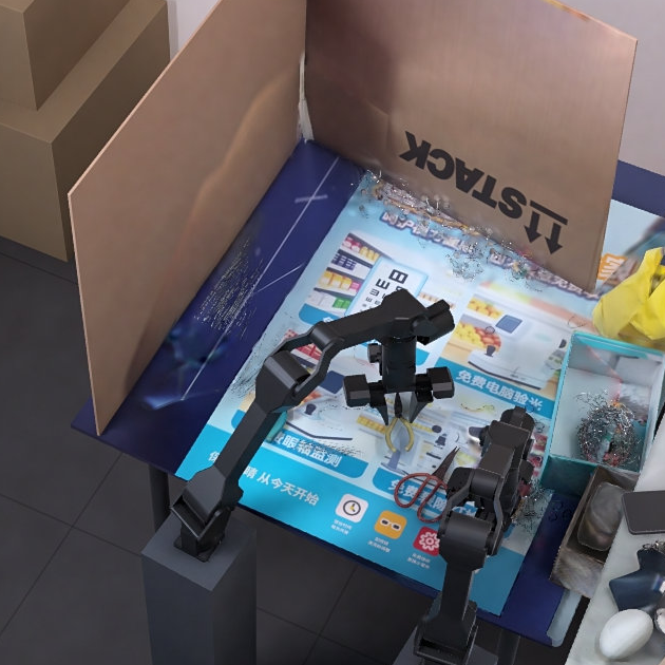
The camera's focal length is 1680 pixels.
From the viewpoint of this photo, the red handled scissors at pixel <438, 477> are 292 centimeters away.
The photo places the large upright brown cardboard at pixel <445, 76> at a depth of 305 centimeters.
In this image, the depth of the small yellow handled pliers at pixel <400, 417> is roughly 295 centimeters.
